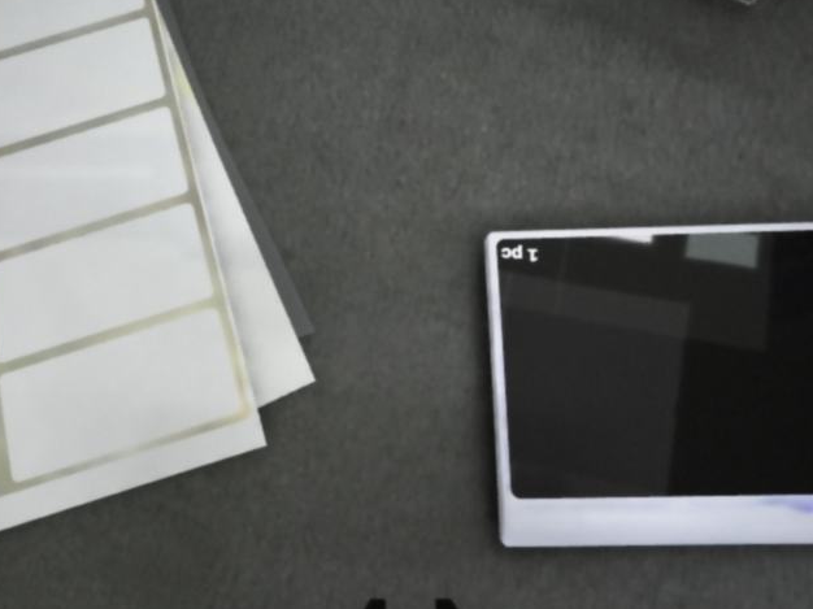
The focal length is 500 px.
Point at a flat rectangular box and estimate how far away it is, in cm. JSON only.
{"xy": [683, 425], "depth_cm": 18.5}
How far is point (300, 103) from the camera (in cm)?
23.7
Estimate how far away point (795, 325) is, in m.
0.191
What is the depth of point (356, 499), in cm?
20.1
